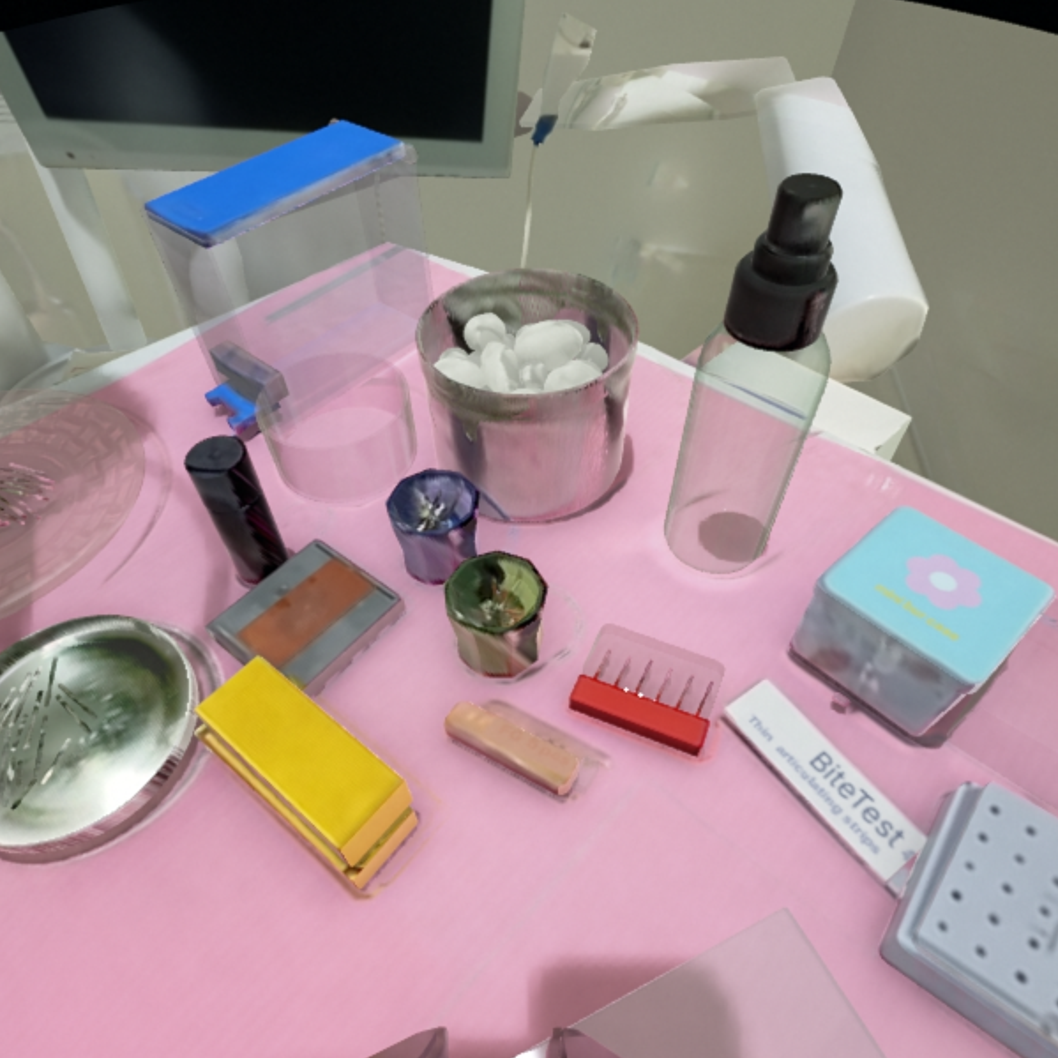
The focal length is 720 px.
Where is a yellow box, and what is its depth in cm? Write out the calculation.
Location: (237, 721)
Opposite edges: (221, 685), (395, 847)
Size in pixels = sqrt((395 - 221)^2 + (847 - 685)^2) = 238 px
True size ≈ 6.6 cm
Distance from the camera = focal length * true size / size in pixels = 720 * 6.6 / 238 = 20.0 cm
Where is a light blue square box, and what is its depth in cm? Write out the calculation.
Location: (926, 606)
Opposite edges: (858, 696), (970, 540)
Size in pixels = sqrt((970 - 858)^2 + (696 - 540)^2) = 192 px
True size ≈ 5.5 cm
Distance from the camera = focal length * true size / size in pixels = 720 * 5.5 / 192 = 20.6 cm
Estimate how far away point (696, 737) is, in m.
0.205
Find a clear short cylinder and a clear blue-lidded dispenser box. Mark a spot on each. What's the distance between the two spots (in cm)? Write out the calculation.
Clear short cylinder: pixel (341, 430), depth ≈ 29.9 cm
Clear blue-lidded dispenser box: pixel (324, 281), depth ≈ 27.9 cm
Difference in the image plane ≈ 5.4 cm
Depth difference = 29.9 - 27.9 = 2.0 cm
Total distance = sqrt(difference in the image plane^2 + depth difference^2) = sqrt(5.4^2 + 2.0^2) = 5.8 cm
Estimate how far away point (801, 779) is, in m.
0.201
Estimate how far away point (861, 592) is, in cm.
19.9
